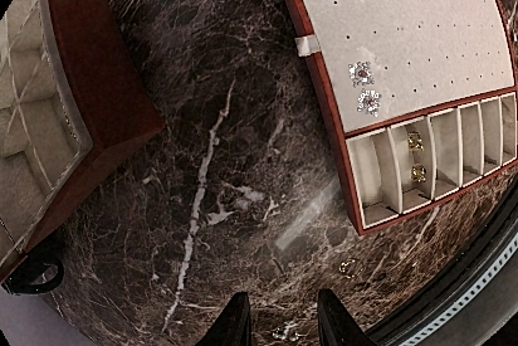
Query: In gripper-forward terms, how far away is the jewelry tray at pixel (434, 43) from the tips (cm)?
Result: 4.7
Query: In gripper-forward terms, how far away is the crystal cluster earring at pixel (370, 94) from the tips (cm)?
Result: 4.2
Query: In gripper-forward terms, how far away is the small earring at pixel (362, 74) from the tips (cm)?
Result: 4.1
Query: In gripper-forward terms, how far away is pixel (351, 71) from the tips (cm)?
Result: 4.3
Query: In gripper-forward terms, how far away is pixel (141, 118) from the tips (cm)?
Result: 4.4
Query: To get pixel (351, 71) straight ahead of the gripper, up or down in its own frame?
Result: up
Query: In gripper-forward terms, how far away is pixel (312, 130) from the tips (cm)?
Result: 6.6
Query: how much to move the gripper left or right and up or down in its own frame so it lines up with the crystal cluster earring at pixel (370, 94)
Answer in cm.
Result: 4.3 to the right, 8.4 up
